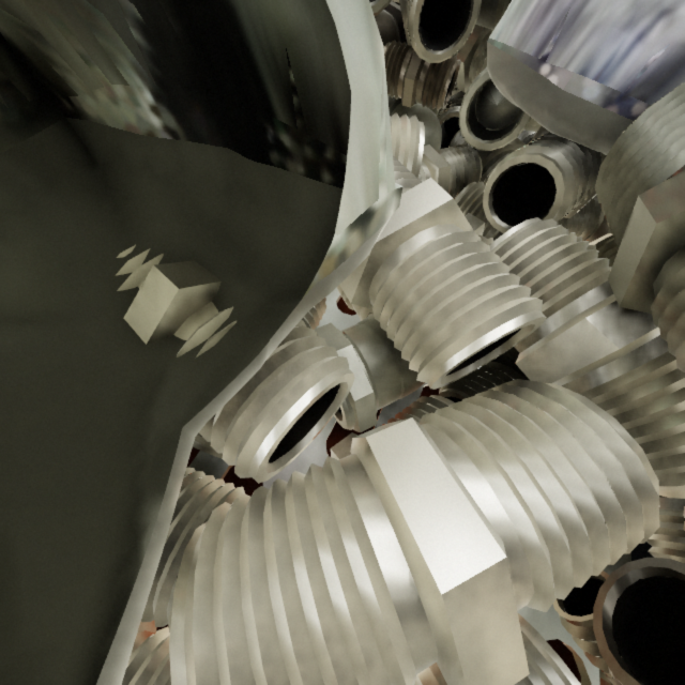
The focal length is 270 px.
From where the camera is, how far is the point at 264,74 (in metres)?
0.02

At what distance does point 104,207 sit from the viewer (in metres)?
0.04

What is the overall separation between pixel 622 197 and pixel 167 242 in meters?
0.06

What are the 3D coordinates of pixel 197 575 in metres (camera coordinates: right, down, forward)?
(-0.011, 0.018, 0.020)

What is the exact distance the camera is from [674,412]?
3.2cm

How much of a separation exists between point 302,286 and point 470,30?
0.324 ft

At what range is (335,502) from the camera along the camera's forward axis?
0.076 feet

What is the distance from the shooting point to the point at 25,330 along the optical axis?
0.093ft

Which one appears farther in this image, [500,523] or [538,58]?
[538,58]

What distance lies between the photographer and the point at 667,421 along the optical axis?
1.28 inches

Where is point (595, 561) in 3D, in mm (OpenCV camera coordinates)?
(22, 19, 23)

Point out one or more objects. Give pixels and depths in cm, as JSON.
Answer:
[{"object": "silver fitting", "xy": [446, 314], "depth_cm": 3.2}]

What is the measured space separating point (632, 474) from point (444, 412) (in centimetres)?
1.6

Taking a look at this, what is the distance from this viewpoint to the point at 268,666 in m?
0.02

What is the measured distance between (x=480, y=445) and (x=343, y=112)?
0.097ft

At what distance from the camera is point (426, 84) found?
0.09 meters
